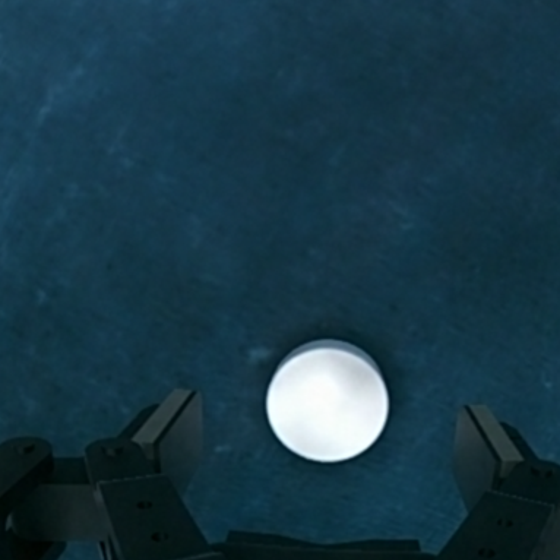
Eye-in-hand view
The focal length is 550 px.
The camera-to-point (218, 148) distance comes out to 18.5 cm.
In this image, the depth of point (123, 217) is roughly 19.0 cm.
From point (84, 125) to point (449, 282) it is 14.2 cm.
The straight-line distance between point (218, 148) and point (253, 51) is 3.6 cm.
